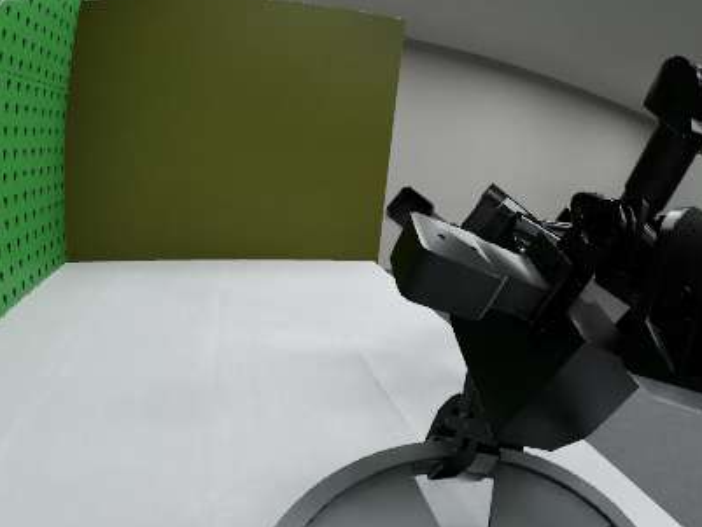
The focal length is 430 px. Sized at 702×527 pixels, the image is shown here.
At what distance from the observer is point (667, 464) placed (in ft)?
4.383

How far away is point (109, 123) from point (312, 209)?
638mm

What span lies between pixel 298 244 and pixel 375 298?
373mm

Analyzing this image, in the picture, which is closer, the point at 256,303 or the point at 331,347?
the point at 331,347

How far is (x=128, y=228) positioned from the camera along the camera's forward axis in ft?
3.596

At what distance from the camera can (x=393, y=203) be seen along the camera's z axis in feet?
1.731

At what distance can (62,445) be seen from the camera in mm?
377

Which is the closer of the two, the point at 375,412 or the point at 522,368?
the point at 522,368

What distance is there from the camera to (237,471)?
38.9 cm

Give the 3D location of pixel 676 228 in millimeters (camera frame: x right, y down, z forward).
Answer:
(162, -22, 171)

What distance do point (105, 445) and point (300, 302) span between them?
1.792 feet

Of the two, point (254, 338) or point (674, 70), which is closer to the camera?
point (674, 70)

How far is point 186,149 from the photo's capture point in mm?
1088

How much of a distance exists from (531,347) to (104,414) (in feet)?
1.605

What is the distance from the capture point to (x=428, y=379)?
2.018 ft

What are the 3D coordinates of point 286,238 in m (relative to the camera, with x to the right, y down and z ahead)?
(-0.187, -0.072, 1.228)

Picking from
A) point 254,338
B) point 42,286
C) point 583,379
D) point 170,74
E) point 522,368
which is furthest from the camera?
point 170,74

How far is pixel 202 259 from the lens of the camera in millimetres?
1177

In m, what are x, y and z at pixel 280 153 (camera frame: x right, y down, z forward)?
(-0.197, -0.308, 1.160)

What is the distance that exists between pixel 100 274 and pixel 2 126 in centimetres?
46.2

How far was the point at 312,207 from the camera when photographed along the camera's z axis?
4.015 ft

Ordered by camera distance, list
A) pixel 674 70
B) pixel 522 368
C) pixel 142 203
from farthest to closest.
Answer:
pixel 142 203 > pixel 674 70 > pixel 522 368

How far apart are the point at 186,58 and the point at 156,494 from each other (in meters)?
1.063
